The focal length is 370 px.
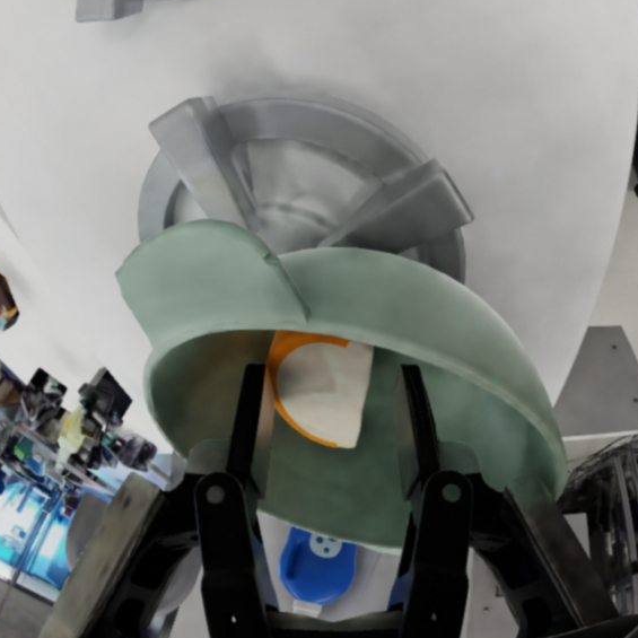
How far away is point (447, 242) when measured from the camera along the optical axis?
11.2 cm

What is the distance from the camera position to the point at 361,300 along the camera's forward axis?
0.198ft

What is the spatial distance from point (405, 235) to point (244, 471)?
75 millimetres

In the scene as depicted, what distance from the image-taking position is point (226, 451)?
3.59 inches

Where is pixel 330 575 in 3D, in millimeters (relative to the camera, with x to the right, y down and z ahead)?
(8, 224, 271)

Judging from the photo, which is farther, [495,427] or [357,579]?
[357,579]

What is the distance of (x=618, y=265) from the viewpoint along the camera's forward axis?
93.4cm

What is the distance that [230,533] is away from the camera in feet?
0.230

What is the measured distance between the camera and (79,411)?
99.9 cm

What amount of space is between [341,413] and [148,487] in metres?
0.065

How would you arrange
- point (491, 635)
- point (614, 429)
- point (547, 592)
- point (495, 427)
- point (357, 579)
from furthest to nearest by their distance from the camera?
point (491, 635), point (614, 429), point (357, 579), point (495, 427), point (547, 592)

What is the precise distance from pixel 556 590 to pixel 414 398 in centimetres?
6.4

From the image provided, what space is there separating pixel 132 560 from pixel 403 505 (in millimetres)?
106

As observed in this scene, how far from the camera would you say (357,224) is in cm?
10.2

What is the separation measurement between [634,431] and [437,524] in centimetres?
42.3

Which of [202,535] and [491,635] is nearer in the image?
[202,535]

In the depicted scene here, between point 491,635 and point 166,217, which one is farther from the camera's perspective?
point 491,635

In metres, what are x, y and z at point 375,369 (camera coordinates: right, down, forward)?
(0.021, 0.019, 0.135)

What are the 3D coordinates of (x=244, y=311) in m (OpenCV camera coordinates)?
(-0.012, -0.001, 0.059)

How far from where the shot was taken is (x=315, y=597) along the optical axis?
25.7 cm

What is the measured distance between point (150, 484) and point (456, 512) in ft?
0.233

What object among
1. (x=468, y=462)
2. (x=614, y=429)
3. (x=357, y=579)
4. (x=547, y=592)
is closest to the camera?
(x=547, y=592)

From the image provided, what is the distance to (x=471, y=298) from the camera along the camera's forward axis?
73 millimetres
